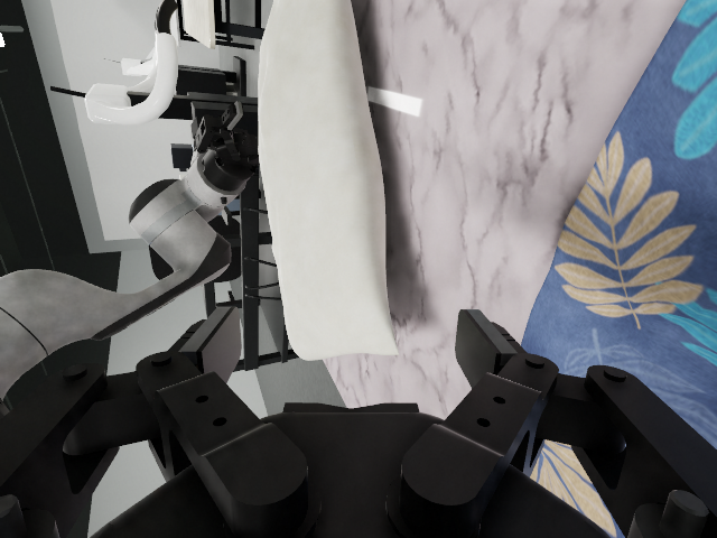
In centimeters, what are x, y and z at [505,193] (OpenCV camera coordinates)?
(10.0, -5.1, 25.3)

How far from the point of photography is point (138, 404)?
94 mm

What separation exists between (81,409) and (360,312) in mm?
240

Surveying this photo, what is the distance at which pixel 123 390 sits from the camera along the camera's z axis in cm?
9.4

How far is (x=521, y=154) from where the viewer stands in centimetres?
23.8

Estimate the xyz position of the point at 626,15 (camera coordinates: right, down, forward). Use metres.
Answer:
(0.128, -0.121, 0.177)

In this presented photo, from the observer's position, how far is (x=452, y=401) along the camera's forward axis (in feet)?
1.089

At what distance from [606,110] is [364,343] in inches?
9.18

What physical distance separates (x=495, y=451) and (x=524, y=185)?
0.211 m

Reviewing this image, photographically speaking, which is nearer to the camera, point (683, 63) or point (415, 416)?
point (415, 416)

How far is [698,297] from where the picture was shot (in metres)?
0.151

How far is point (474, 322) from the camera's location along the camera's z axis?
0.426 ft

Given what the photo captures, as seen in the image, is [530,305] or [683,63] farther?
[530,305]

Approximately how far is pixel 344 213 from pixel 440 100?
0.396 feet

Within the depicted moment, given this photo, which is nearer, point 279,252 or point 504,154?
point 504,154

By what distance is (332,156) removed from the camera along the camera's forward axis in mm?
325

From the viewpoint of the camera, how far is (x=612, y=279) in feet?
0.614
